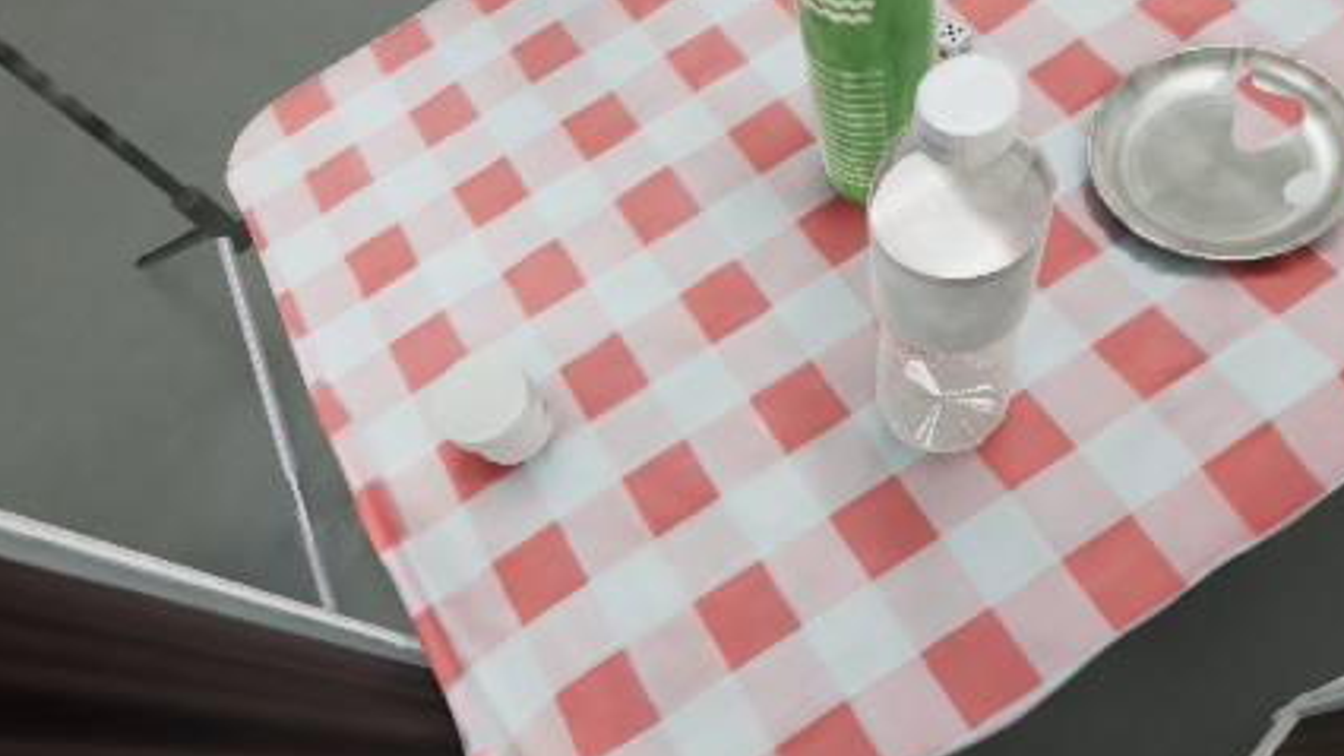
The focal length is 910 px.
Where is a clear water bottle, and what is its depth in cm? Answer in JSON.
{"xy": [940, 235], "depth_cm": 29.8}
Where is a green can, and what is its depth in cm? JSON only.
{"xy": [893, 33], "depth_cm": 40.2}
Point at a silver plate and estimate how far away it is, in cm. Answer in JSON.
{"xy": [1187, 210], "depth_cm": 48.2}
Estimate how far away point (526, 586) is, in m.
0.469
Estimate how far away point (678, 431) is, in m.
0.486
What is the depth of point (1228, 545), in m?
0.417
